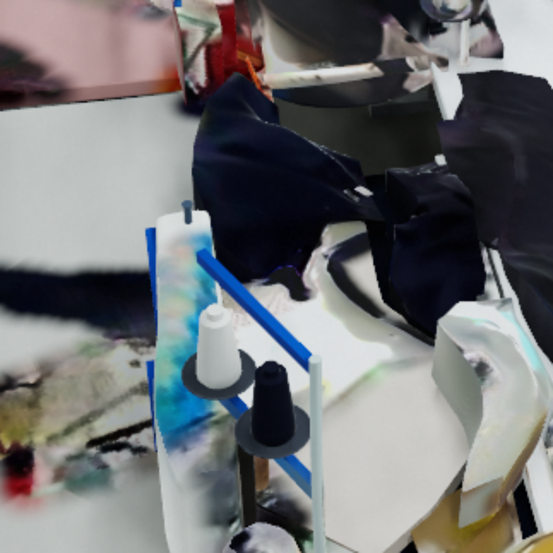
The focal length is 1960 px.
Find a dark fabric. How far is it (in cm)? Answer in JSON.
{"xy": [439, 230], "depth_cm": 336.9}
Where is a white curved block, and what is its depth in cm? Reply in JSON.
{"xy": [483, 382], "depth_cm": 297.7}
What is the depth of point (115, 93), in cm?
371.9
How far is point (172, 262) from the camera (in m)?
3.027
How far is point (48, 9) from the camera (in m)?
3.875
